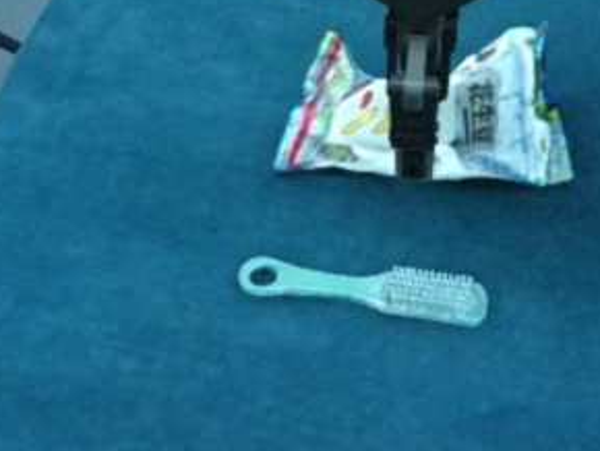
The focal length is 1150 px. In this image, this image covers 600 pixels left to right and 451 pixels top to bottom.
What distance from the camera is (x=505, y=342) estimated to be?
72.1 cm

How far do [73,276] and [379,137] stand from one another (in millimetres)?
228

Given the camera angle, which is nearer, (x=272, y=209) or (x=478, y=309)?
(x=478, y=309)

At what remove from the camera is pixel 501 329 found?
728mm

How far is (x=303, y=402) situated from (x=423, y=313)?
0.098 m

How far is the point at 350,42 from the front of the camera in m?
0.931

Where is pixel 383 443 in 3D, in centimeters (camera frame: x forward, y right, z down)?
(67.6, 4.9, 12.7)

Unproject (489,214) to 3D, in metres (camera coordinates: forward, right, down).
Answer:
(0.795, 0.131, -0.008)

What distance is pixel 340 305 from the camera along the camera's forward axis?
0.747 m

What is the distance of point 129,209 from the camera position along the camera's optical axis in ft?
2.666

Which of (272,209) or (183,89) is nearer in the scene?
(272,209)

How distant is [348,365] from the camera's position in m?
0.715

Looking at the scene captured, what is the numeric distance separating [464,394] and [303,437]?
0.331 feet

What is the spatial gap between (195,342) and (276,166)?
0.155 metres

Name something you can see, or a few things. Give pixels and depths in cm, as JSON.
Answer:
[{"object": "white snack bag", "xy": [491, 127], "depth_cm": 78.9}, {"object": "light green brush", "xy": [394, 292], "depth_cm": 73.7}]

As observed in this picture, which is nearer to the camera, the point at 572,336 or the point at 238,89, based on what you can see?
the point at 572,336

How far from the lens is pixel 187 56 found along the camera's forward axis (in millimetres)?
927

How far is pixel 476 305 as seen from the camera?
0.735 m
